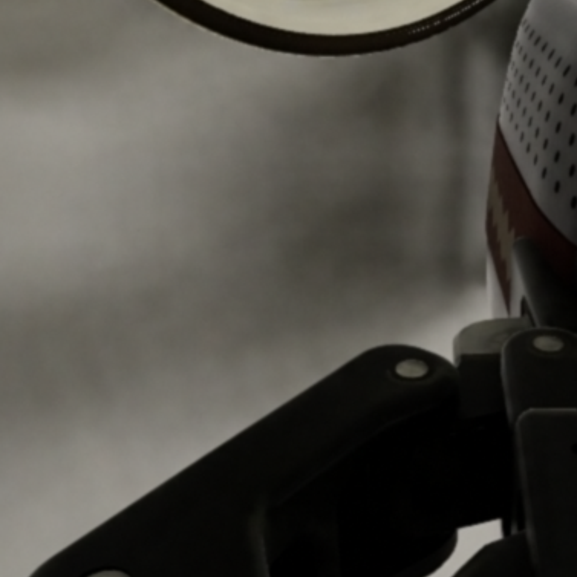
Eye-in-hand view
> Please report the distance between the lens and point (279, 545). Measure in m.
0.104
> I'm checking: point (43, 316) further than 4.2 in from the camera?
yes
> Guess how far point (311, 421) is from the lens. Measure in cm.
11.3
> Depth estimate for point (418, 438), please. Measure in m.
0.119
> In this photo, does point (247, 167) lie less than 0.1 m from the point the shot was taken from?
no
